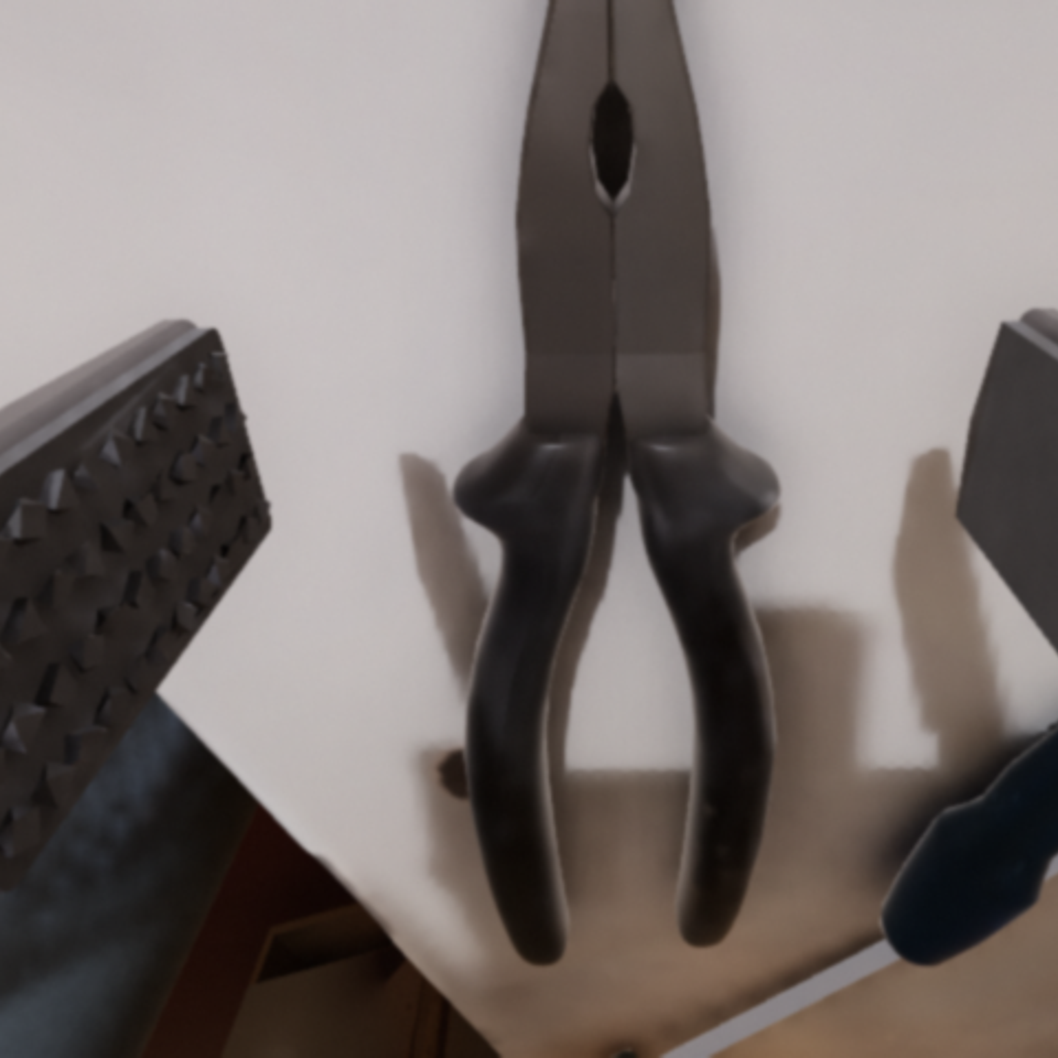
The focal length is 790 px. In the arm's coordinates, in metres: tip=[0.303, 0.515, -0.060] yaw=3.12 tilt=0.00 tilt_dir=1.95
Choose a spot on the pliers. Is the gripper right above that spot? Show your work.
Pliers: at (611, 320)
Going straight down, the gripper lands at: (613, 346)
Offset right in the picture ≈ 0.000 m
Offset up in the picture ≈ 0.004 m
Picture right, in the arm's axes = (cos(yaw), sin(yaw)) = (cos(3.12), sin(3.12)) = (-1.000, 0.022)
Picture up, in the arm's axes = (-sin(yaw), cos(yaw)) = (-0.022, -1.000)
Move = offset right · picture right + offset up · picture up = 0.000 · (-1.000, 0.022) + 0.004 · (-0.022, -1.000) = (0.000, -0.004) m
Goal = tip + move = (0.303, 0.515) + (0.000, -0.004) = (0.303, 0.511) m
Length of the move = √(0.000² + (-0.004)²) = 0.004 m
Lined up (within 0.02 m)? 0.004 < 0.02, so yes
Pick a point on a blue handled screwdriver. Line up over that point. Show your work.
Blue handled screwdriver: at (948, 907)
Going straight down, the gripper lands at: (613, 346)
Offset right in the picture ≈ 0.075 m
Offset up in the picture ≈ -0.131 m
Picture right, in the arm's axes = (cos(yaw), sin(yaw)) = (cos(3.12), sin(3.12)) = (-1.000, 0.022)
Picture up, in the arm's axes = (-sin(yaw), cos(yaw)) = (-0.022, -1.000)
Move = offset right · picture right + offset up · picture up = 0.075 · (-1.000, 0.022) + (-0.131) · (-0.022, -1.000) = (-0.072, 0.133) m
Goal = tip + move = (0.303, 0.515) + (-0.072, 0.133) = (0.231, 0.648) m
Length of the move = √((-0.072)² + 0.133²) = 0.151 m
Lined up to begin with (within 0.02 m)? 0.151 ≥ 0.02, so no
